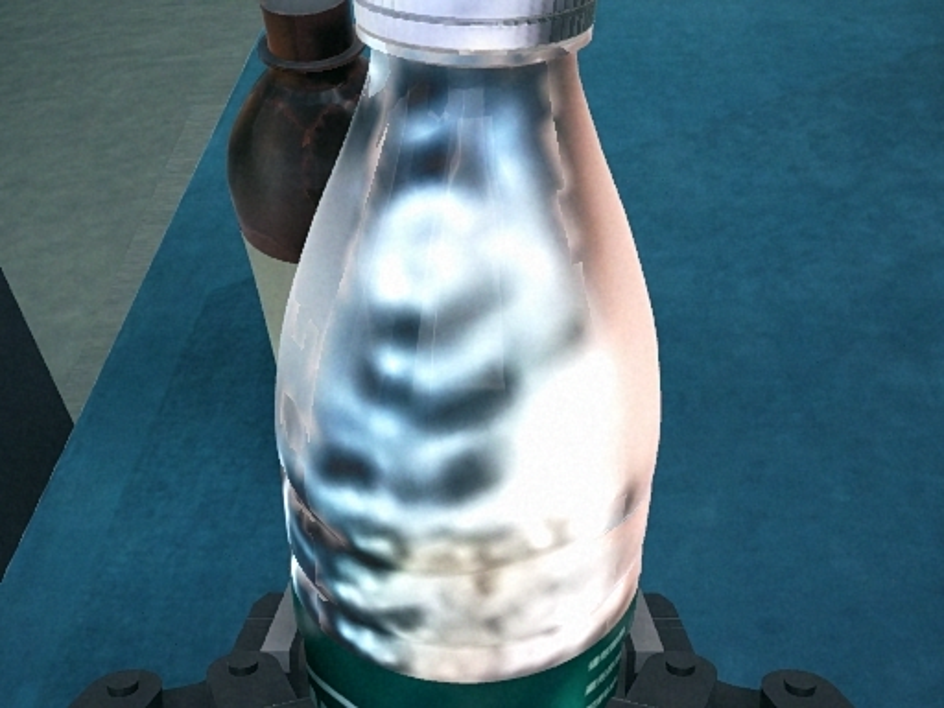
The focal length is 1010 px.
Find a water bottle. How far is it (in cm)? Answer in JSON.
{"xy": [456, 565], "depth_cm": 14.7}
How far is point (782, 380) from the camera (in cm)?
43.1
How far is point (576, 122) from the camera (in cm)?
13.6
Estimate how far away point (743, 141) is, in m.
0.57
